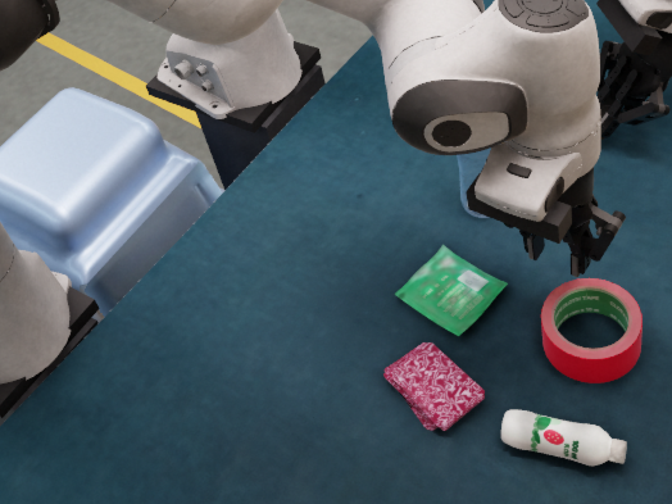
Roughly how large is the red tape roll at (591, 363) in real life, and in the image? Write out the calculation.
True size ~ 10.9 cm
Edge pixels: (591, 278), (591, 383)
Size in pixels = 383 - 278 = 105 px
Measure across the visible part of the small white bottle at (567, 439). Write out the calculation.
True size ~ 10.3 cm
Edge pixels: (501, 426), (610, 449)
Size in pixels = sqrt((610 - 501)**2 + (449 - 426)**2) = 111 px
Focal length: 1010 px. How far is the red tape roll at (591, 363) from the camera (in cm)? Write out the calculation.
Distance = focal length * true size / size in pixels = 1010 * 10.9 / 105 = 104.8 cm
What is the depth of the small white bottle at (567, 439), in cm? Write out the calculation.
Distance = focal length * true size / size in pixels = 1010 * 10.3 / 111 = 93.7 cm
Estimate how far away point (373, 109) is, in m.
1.402
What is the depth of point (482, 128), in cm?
83.2
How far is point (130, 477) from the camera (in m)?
1.079
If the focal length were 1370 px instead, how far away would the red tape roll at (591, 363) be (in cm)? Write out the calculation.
Distance = focal length * true size / size in pixels = 1370 * 10.9 / 105 = 142.2 cm
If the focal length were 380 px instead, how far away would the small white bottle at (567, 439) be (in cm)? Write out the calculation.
Distance = focal length * true size / size in pixels = 380 * 10.3 / 111 = 35.3 cm
